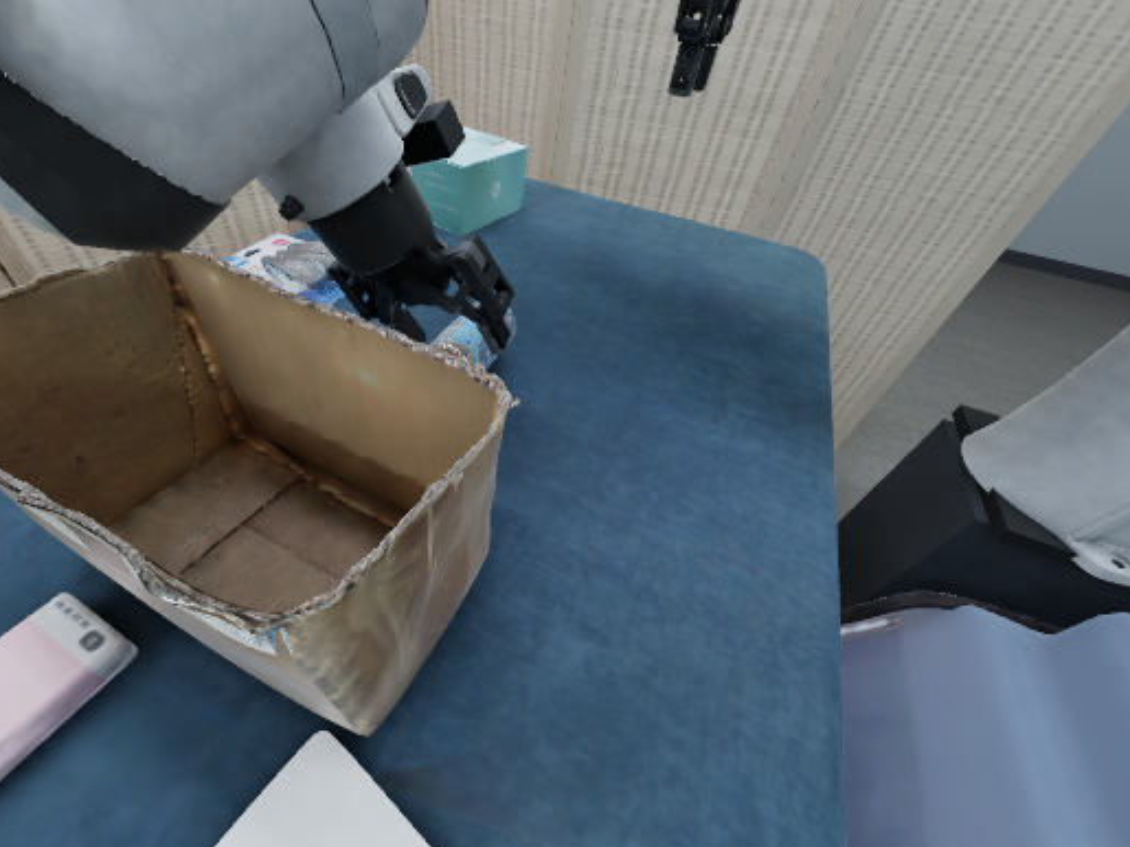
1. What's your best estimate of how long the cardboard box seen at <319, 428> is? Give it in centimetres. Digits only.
26.5
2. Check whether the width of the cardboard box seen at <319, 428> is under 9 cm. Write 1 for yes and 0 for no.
0
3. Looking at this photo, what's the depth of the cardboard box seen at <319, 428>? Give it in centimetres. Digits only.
31.8
